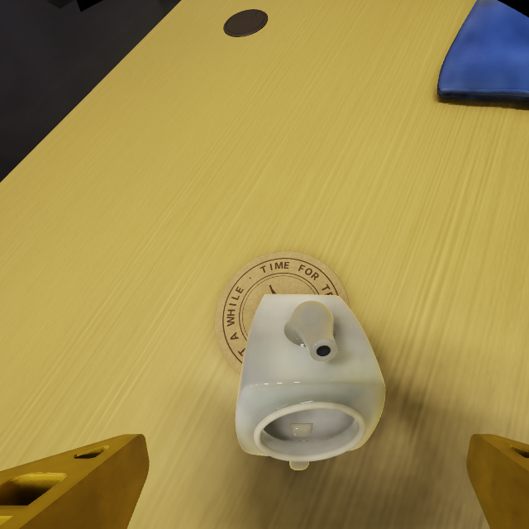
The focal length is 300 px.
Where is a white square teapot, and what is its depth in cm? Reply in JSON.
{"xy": [313, 371], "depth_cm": 11.8}
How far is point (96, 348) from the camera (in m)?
0.226
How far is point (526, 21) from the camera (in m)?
0.278
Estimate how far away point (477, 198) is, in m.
0.231
